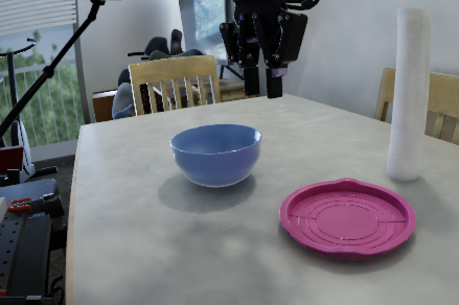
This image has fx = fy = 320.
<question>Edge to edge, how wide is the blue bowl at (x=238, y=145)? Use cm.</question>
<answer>13</answer>
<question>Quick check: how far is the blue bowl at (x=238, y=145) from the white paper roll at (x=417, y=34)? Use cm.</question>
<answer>36</answer>
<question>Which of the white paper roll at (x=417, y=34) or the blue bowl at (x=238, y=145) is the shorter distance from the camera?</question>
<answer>white paper roll</answer>
